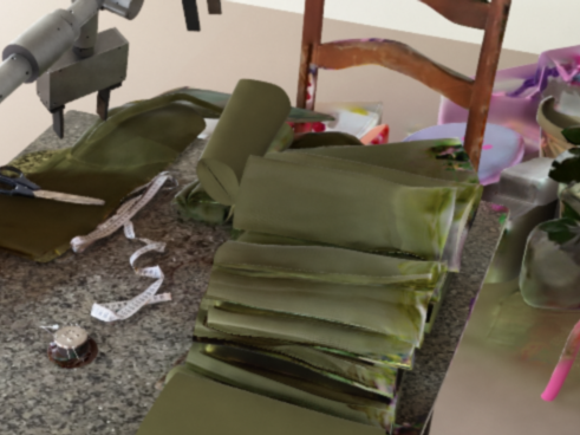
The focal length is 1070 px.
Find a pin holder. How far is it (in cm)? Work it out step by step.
Position in the image: (70, 345)
Edge pixels: (60, 328), (81, 366)
Span in pixels = √((81 - 60)² + (366 - 328)²) = 43 px
Actual span ≈ 6.4 cm
Depth = focal length · actual span / span in pixels = 1070 · 6.4 / 43 = 159.3 cm
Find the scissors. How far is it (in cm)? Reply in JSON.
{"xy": [21, 190], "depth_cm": 185.6}
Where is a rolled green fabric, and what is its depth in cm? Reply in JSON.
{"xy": [248, 124], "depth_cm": 184.1}
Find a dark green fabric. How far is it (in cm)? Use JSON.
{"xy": [17, 219], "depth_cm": 180.2}
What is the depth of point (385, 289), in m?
1.42
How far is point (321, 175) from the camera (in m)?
1.58
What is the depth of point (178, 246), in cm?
175.2
